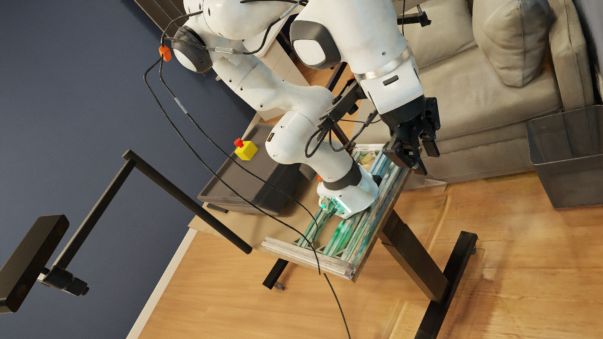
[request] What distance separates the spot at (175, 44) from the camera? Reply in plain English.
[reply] Looks like 30.2 inches.
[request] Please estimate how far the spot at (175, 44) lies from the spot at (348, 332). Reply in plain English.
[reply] Looks like 58.2 inches.
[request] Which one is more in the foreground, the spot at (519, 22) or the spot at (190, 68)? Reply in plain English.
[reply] The spot at (190, 68) sits closer.
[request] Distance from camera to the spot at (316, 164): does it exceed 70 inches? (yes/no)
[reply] No
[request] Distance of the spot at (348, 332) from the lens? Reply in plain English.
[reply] About 65.0 inches.
